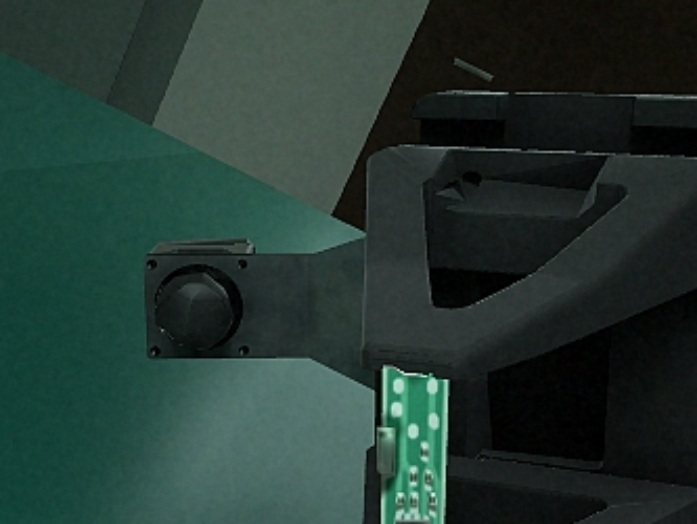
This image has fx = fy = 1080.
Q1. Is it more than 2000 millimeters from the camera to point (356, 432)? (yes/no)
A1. no

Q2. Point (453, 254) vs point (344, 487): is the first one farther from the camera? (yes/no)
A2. no

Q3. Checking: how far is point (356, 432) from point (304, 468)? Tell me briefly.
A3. About 94 millimeters apart.

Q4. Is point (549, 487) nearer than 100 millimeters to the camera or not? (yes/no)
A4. no

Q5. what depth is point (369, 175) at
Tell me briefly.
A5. Its depth is about 201 millimeters.

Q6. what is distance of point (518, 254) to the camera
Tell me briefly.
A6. Maybe 192 millimeters.

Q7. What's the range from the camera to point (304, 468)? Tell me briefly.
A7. Somewhere near 602 millimeters.

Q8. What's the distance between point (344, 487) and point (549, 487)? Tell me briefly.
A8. Straight line: 412 millimeters.

